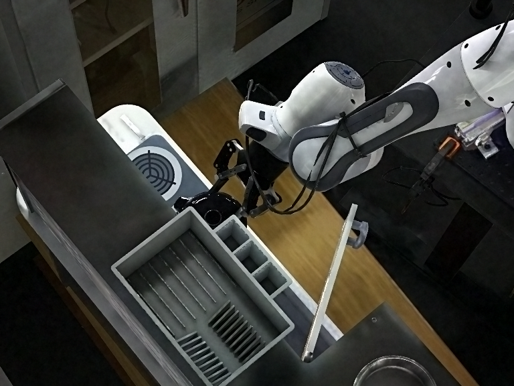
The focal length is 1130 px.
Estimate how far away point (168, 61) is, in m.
2.76
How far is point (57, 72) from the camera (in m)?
2.43
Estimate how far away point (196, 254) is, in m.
1.69
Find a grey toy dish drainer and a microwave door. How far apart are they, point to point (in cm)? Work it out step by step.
Grey toy dish drainer: at (211, 313), depth ~ 165.6 cm
Microwave door: at (319, 311), depth ~ 167.8 cm
Difference in the image plane ~ 15.9 cm
Depth difference = 167.8 - 165.6 = 2.2 cm
Total distance = sqrt(difference in the image plane**2 + depth difference**2) = sqrt(15.9**2 + 2.2**2) = 16.1 cm
